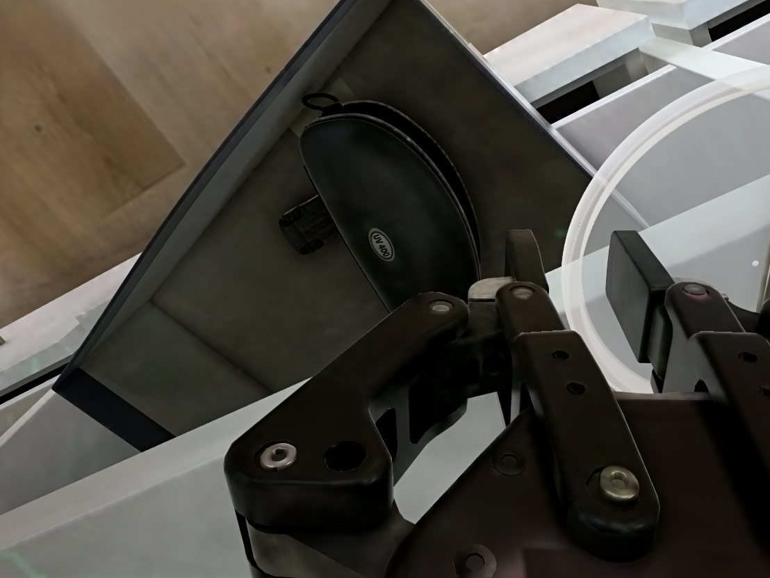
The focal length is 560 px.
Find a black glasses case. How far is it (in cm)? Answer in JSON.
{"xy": [375, 174], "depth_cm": 30.5}
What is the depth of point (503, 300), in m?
0.12
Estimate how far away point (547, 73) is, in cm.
37.8
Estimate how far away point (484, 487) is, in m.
0.08
